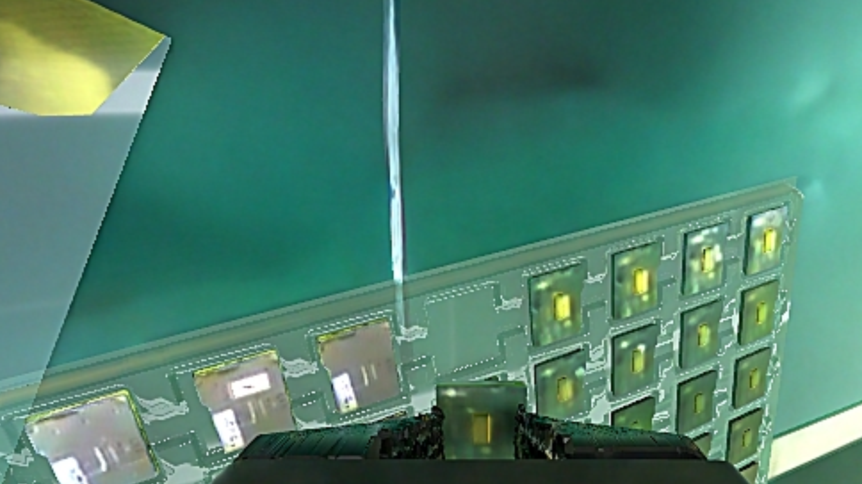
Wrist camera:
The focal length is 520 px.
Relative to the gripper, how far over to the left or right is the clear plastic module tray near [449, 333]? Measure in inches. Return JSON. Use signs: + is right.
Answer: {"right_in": -0.5}
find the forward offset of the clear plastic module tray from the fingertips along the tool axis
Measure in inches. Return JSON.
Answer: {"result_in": 1.9}
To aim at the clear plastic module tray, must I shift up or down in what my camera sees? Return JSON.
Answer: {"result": "up"}
